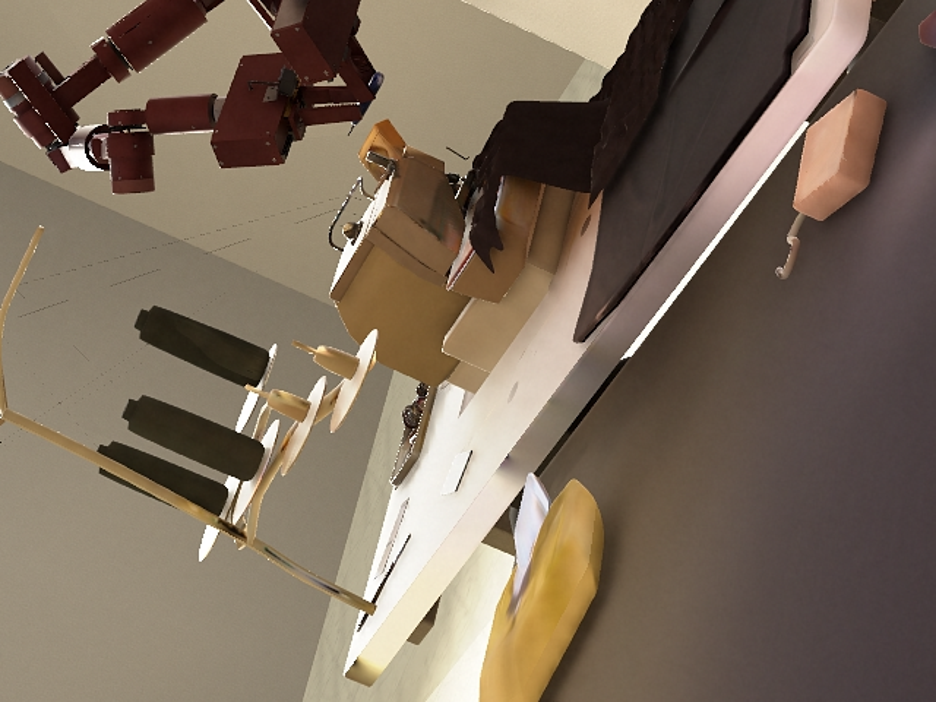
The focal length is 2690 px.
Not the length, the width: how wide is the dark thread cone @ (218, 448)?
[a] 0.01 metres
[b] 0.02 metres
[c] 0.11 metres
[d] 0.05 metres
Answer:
[d] 0.05 metres
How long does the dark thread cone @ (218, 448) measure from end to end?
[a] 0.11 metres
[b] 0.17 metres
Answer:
[b] 0.17 metres
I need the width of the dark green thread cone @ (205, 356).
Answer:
0.05 metres.
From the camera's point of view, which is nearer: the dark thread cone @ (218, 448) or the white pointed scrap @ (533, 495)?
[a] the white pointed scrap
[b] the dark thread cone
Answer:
[a] the white pointed scrap
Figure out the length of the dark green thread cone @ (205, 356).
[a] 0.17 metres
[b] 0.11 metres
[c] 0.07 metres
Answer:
[a] 0.17 metres
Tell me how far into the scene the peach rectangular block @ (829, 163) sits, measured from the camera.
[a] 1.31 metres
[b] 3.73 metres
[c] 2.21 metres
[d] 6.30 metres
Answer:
[c] 2.21 metres
